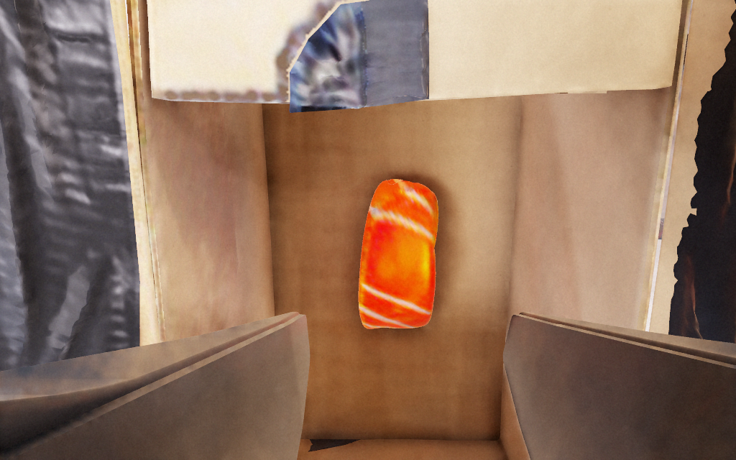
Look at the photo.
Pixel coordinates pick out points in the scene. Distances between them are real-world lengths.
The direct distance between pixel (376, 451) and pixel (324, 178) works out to 4.9 in.
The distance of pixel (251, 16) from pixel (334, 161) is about 4.5 in.
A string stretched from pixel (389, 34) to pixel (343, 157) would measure 4.5 in.
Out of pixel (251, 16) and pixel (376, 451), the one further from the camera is pixel (376, 451).
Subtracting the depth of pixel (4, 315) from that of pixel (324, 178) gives 4.4 in.
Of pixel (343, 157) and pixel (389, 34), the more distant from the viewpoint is pixel (343, 157).
